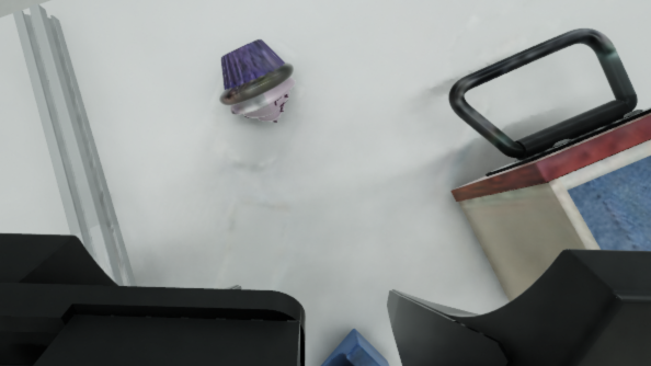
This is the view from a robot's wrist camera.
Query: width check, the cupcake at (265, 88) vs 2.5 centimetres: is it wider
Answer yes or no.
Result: yes
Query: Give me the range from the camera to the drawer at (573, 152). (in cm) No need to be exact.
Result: roughly 13 centimetres
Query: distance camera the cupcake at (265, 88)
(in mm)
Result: roughly 187 millimetres
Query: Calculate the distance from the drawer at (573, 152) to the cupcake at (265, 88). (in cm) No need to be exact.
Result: roughly 16 centimetres
